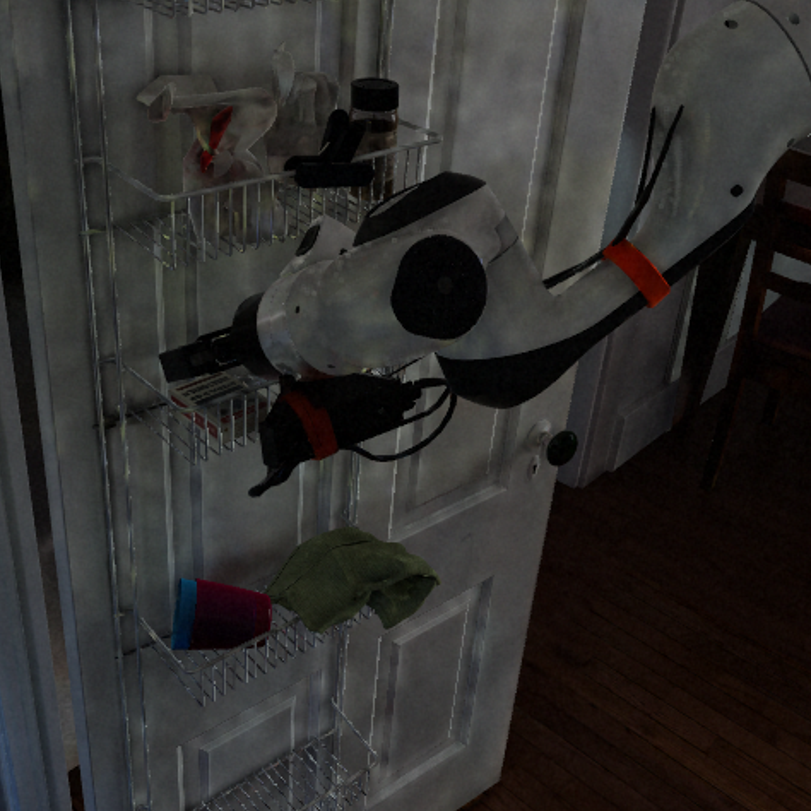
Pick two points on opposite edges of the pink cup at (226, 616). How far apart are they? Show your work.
True span ≈ 8.2 cm
Edge pixels: (195, 614), (270, 621)
Span in pixels = √((270 - 195)² + (621 - 614)²) = 75 px
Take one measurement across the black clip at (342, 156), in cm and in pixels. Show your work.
True span ≈ 6.2 cm
Edge pixels: (313, 187), (366, 131)
Span in pixels = √((366 - 313)² + (187 - 131)²) = 77 px
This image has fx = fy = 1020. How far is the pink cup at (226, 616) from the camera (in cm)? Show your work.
Depth = focal length · true span / span in pixels = 1020 · 8.2 / 75 = 111.5 cm
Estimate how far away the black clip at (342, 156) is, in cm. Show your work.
Depth = focal length · true span / span in pixels = 1020 · 6.2 / 77 = 82.1 cm
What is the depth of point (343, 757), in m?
1.493
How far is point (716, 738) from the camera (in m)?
1.986
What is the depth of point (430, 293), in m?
0.659
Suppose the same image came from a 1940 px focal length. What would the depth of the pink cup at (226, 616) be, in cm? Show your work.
Depth = focal length · true span / span in pixels = 1940 · 8.2 / 75 = 212.1 cm
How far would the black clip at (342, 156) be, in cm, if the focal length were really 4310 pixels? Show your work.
Depth = focal length · true span / span in pixels = 4310 · 6.2 / 77 = 347.0 cm
